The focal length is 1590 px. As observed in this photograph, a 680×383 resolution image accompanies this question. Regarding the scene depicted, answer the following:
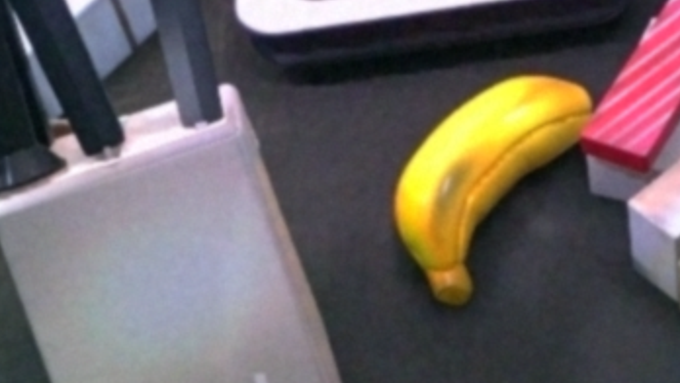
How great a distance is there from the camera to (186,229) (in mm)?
422

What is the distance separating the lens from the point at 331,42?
59.7cm

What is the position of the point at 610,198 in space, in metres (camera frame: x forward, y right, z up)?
(0.552, 0.095, -0.002)

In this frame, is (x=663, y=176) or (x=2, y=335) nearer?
(x=663, y=176)

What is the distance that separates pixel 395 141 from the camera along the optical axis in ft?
1.932

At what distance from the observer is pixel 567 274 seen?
534 mm

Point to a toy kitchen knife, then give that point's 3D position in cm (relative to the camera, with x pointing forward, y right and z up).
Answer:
[92, 118], at (42.1, -6.5, 1.9)

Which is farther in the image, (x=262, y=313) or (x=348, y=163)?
(x=348, y=163)

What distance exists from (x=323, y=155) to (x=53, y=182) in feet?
0.611

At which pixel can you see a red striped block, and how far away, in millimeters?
[677,61], 540 millimeters

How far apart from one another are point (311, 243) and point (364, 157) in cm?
4.2

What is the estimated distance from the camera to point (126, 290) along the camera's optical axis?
1.392 ft

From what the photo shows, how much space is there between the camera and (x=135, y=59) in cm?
64.5

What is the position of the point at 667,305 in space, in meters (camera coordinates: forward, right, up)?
(0.518, 0.108, -0.038)

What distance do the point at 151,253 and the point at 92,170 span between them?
2.6 cm

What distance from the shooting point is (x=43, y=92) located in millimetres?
617

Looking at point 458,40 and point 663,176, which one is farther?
point 458,40

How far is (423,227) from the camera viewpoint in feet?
1.736

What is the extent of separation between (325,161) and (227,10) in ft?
0.324

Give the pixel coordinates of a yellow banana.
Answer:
(440,208)
